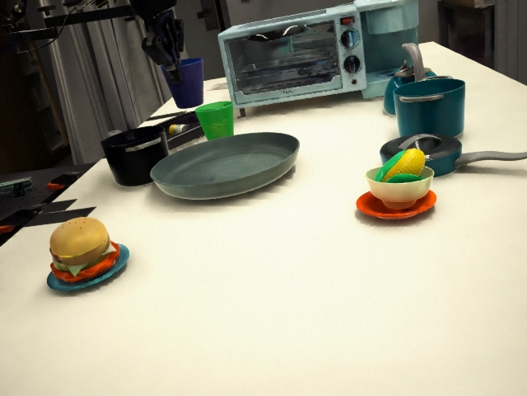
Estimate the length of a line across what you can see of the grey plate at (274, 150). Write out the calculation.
True size ≈ 24.4 cm
Edge pixels: (154, 181), (297, 152)
Size in pixels = √((297 - 154)² + (181 - 152)²) = 146 px
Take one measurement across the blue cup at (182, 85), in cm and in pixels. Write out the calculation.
True size ≈ 6.5 cm
Edge pixels: (169, 89), (203, 79)
Size in pixels = √((203 - 169)² + (89 - 79)²) = 35 px
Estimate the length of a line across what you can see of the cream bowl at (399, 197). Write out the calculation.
True size ≈ 7.0 cm
Edge pixels: (368, 187), (429, 187)
Size in pixels = 429 - 368 = 61 px
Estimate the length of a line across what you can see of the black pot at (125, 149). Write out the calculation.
True size ≈ 10.8 cm
Edge pixels: (107, 161), (168, 151)
Size in pixels = √((168 - 107)² + (161 - 151)²) = 62 px
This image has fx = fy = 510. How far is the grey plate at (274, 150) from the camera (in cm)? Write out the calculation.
Distance from the camera = focal length · true size / size in pixels = 510 · 24.4 / 146 = 85.2 cm
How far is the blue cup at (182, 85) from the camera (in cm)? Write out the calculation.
Distance from the camera = focal length · true size / size in pixels = 510 · 6.5 / 35 = 94.7 cm
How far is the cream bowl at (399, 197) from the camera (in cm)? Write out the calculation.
Distance from the camera = focal length · true size / size in pixels = 510 · 7.0 / 61 = 58.5 cm
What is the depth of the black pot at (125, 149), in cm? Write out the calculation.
Distance from the camera = focal length · true size / size in pixels = 510 · 10.8 / 62 = 88.8 cm
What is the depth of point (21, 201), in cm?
104.3
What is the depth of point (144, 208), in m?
0.79
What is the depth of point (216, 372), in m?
0.42
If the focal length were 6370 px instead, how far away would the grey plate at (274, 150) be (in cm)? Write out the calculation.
Distance from the camera = focal length · true size / size in pixels = 6370 · 24.4 / 146 = 1064.6 cm
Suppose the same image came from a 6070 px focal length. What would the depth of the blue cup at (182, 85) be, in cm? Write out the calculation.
Distance from the camera = focal length · true size / size in pixels = 6070 · 6.5 / 35 = 1127.3 cm
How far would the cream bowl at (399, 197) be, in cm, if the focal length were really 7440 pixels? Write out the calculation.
Distance from the camera = focal length · true size / size in pixels = 7440 · 7.0 / 61 = 853.8 cm
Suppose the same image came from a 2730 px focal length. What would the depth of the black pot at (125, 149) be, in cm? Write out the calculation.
Distance from the camera = focal length · true size / size in pixels = 2730 · 10.8 / 62 = 475.5 cm
